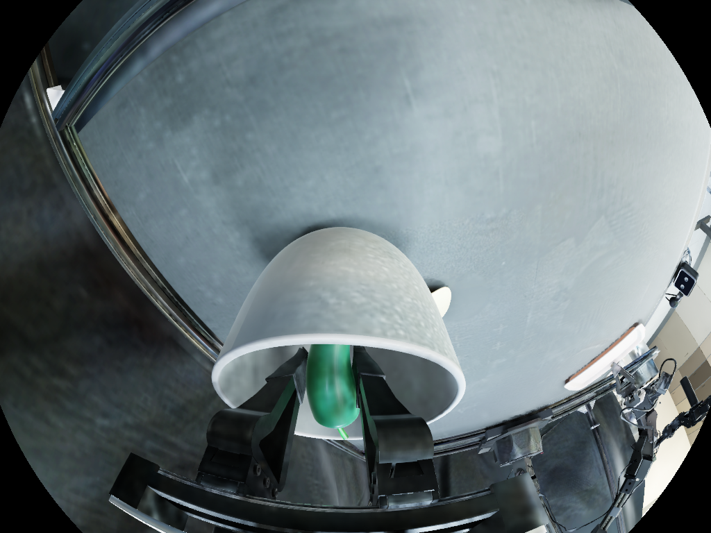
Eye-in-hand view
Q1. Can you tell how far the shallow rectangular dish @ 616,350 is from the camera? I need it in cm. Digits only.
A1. 35.0

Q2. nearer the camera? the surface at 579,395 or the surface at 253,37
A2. surface at 253,37

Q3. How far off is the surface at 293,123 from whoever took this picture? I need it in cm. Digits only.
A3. 13.6

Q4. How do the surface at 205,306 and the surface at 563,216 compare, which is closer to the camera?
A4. surface at 563,216

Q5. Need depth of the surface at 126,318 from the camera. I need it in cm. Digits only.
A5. 17.8

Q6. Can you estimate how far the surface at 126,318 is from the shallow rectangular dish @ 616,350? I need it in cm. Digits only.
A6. 82.0

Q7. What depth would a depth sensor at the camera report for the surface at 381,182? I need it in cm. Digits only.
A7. 16.0

